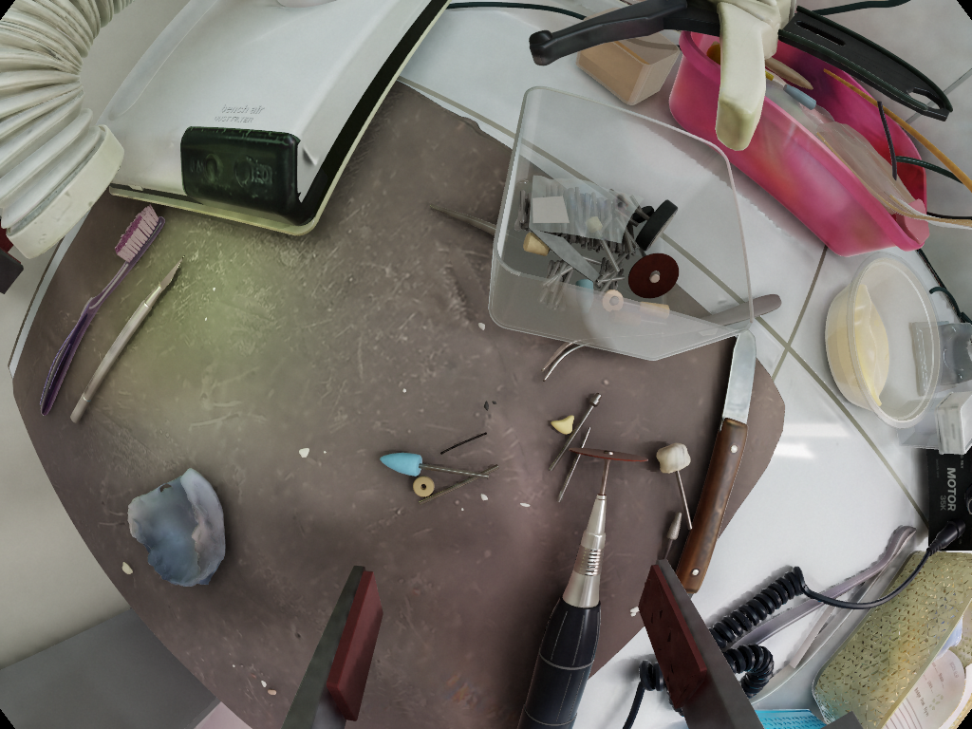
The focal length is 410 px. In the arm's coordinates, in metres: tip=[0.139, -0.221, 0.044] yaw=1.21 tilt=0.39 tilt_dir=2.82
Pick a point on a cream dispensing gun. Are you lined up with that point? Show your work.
Cream dispensing gun: at (741, 108)
Spot straight below the gripper: (505, 533)
Offset right in the image ~ 0.078 m
Offset up in the image ~ 0.157 m
Image right, in the arm's axes = (cos(yaw), sin(yaw)) = (cos(1.21), sin(1.21)) = (0.353, 0.936)
Image up, in the arm's axes = (-sin(yaw), cos(yaw)) = (-0.936, 0.353)
Move = offset right * image right + offset up * image up = 0.078 * (0.353, 0.936) + 0.157 * (-0.936, 0.353) = (-0.119, 0.128) m
Target = tip + move = (0.139, -0.221) + (-0.119, 0.128) = (0.020, -0.093) m
Length of the move = sqrt((-0.119)**2 + 0.128**2) = 0.175 m
Lined up (within 0.02 m)? 0.175 >= 0.02, so no
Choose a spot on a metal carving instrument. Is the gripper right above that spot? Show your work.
Metal carving instrument: at (79, 413)
Spot straight below the gripper: (505, 533)
Offset right in the image ~ -0.295 m
Offset up in the image ~ 0.045 m
Image right, in the arm's axes = (cos(yaw), sin(yaw)) = (cos(1.21), sin(1.21)) = (0.353, 0.936)
Image up, in the arm's axes = (-sin(yaw), cos(yaw)) = (-0.936, 0.353)
Move = offset right * image right + offset up * image up = -0.295 * (0.353, 0.936) + 0.045 * (-0.936, 0.353) = (-0.146, -0.260) m
Target = tip + move = (0.139, -0.221) + (-0.146, -0.260) = (-0.007, -0.481) m
Length of the move = sqrt((-0.146)**2 + (-0.260)**2) = 0.298 m
Lined up (within 0.02 m)? 0.298 >= 0.02, so no
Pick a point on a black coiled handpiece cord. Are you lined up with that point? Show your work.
Black coiled handpiece cord: at (766, 596)
Spot straight below the gripper: (505, 533)
Offset right in the image ~ 0.149 m
Offset up in the image ~ -0.052 m
Image right, in the arm's axes = (cos(yaw), sin(yaw)) = (cos(1.21), sin(1.21)) = (0.353, 0.936)
Image up, in the arm's axes = (-sin(yaw), cos(yaw)) = (-0.936, 0.353)
Move = offset right * image right + offset up * image up = 0.149 * (0.353, 0.936) + (-0.052) * (-0.936, 0.353) = (0.101, 0.121) m
Target = tip + move = (0.139, -0.221) + (0.101, 0.121) = (0.240, -0.100) m
Length of the move = sqrt(0.101**2 + 0.121**2) = 0.158 m
Lined up (within 0.02 m)? 0.158 >= 0.02, so no
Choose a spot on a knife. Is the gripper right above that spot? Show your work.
Knife: at (696, 570)
Spot straight below the gripper: (505, 533)
Offset right in the image ~ 0.094 m
Offset up in the image ~ -0.022 m
Image right, in the arm's axes = (cos(yaw), sin(yaw)) = (cos(1.21), sin(1.21)) = (0.353, 0.936)
Image up, in the arm's axes = (-sin(yaw), cos(yaw)) = (-0.936, 0.353)
Move = offset right * image right + offset up * image up = 0.094 * (0.353, 0.936) + (-0.022) * (-0.936, 0.353) = (0.054, 0.080) m
Target = tip + move = (0.139, -0.221) + (0.054, 0.080) = (0.193, -0.141) m
Length of the move = sqrt(0.054**2 + 0.080**2) = 0.097 m
Lined up (within 0.02 m)? 0.097 >= 0.02, so no
